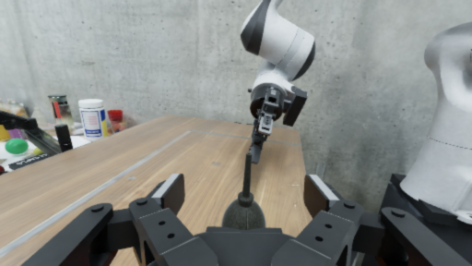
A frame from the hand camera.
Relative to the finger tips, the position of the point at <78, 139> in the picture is higher.
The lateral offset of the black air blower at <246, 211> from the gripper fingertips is 0.4cm right.
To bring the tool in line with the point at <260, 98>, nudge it right.
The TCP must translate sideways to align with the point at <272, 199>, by 6.8cm right.
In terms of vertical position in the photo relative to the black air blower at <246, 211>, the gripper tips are further up.
